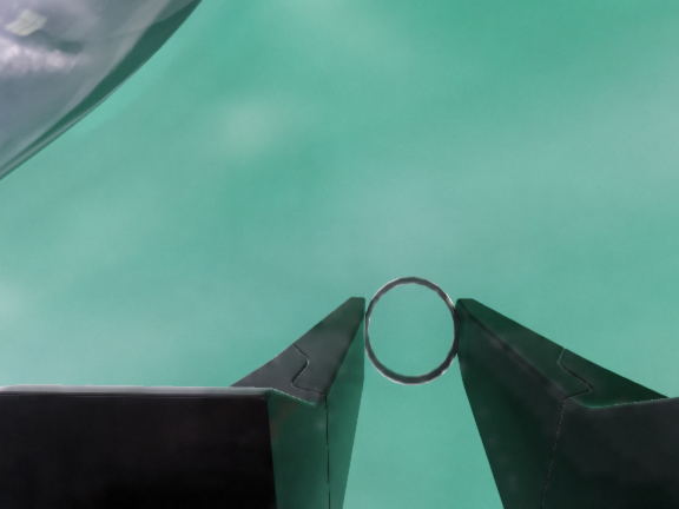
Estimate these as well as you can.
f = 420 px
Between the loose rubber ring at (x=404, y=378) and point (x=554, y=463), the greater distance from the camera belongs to the loose rubber ring at (x=404, y=378).
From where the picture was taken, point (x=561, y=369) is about 6.4 cm away.
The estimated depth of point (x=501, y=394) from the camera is 7.6 cm.
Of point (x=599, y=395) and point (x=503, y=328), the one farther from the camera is point (x=503, y=328).
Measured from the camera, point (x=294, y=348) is 7.4 cm away.
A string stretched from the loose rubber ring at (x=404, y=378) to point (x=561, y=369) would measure 4.9 cm.
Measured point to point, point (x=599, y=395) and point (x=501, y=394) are 2.2 cm apart.
